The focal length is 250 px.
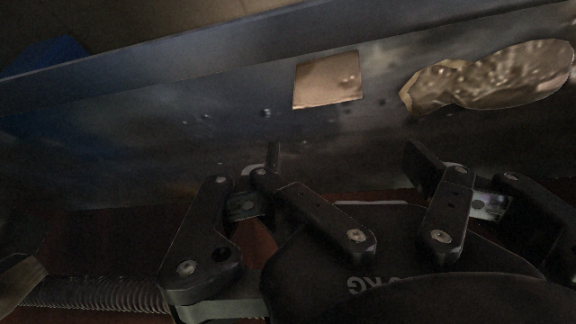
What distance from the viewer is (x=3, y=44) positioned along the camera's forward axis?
781 mm

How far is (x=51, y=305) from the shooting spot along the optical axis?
0.777ft

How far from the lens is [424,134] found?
0.277 m

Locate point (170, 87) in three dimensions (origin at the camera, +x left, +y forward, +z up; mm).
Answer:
(112, 237, 71)

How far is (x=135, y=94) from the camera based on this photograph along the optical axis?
0.247 meters

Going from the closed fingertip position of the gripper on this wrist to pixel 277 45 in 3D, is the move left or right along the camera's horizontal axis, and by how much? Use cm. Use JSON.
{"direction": "left", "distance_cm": 4.1}

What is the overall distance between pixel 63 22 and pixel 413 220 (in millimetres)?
1021

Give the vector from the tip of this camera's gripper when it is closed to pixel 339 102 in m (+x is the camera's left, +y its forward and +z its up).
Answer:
(-0.014, 0.064, 0.047)

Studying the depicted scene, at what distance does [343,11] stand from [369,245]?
121mm

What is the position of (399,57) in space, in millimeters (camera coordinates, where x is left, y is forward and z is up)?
(-89, 199, 84)

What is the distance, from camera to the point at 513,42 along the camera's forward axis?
18.5 cm

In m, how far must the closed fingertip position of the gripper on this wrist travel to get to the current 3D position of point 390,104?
0.106

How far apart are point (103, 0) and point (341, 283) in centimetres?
89.9

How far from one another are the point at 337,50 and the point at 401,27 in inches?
2.56

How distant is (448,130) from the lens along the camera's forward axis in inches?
10.59

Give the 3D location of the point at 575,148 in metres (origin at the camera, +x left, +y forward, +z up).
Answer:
(-0.330, 0.285, 0.016)

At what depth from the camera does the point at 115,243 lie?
0.309 m

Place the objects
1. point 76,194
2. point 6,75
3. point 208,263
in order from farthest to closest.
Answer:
point 6,75, point 76,194, point 208,263

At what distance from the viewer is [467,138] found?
0.915 ft

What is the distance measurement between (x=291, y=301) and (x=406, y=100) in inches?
8.85

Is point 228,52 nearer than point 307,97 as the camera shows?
Yes

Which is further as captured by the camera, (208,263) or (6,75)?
(6,75)

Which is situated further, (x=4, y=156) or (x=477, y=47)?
(x=4, y=156)

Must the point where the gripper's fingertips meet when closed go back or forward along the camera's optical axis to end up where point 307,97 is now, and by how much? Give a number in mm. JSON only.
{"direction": "forward", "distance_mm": 62}

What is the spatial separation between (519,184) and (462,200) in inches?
1.48

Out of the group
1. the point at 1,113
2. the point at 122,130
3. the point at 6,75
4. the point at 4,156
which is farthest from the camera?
the point at 6,75

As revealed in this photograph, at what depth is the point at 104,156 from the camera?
0.347 metres
